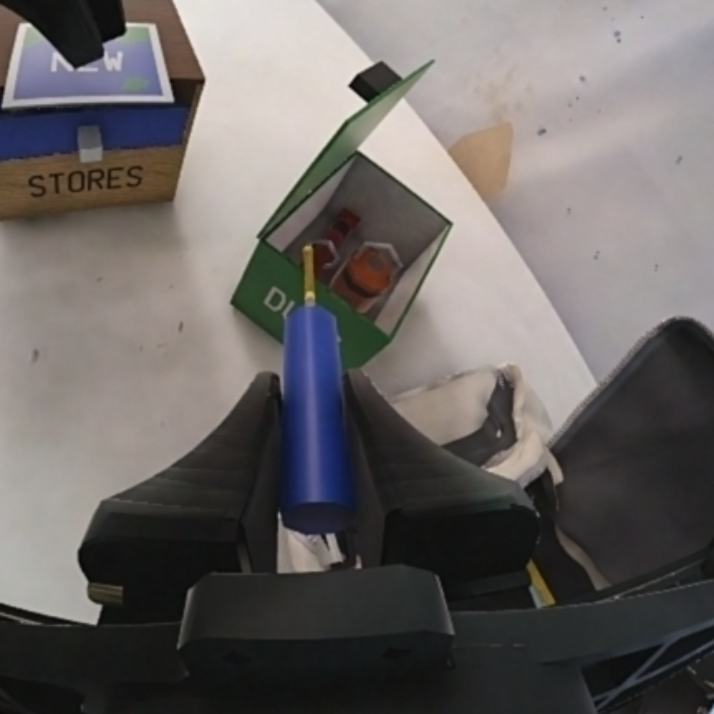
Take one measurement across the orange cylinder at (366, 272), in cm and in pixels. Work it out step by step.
Actual span ≈ 4.3 cm
Edges: (348, 258), (387, 288)
Apparent span = √((387 − 348)² + (288 − 258)²) = 49 px
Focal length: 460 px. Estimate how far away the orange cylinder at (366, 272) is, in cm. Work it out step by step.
Depth = focal length × actual span / apparent span = 460 × 4.3 / 49 = 40.4 cm
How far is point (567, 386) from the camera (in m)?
0.508
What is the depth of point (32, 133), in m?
0.279
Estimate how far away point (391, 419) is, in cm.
9.1
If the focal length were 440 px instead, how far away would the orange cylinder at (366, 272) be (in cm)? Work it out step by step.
Depth = focal length × actual span / apparent span = 440 × 4.3 / 49 = 38.6 cm
